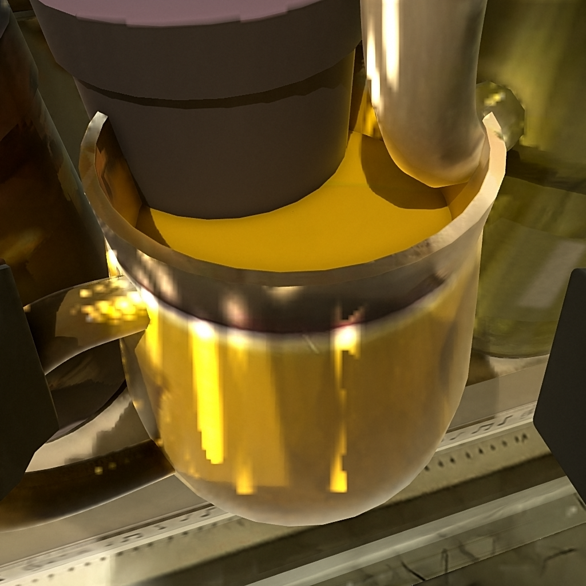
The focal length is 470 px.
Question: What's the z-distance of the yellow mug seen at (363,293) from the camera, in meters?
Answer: 0.063 meters or so.

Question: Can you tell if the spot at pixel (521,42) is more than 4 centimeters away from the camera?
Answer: Yes.

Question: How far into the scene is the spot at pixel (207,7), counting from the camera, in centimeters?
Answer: The depth is 6.6 centimeters.

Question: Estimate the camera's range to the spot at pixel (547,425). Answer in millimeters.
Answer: Roughly 65 millimeters from the viewpoint.

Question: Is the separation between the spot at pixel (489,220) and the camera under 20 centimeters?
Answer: Yes.

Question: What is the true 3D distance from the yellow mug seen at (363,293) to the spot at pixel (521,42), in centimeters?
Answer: roughly 5.5 centimeters

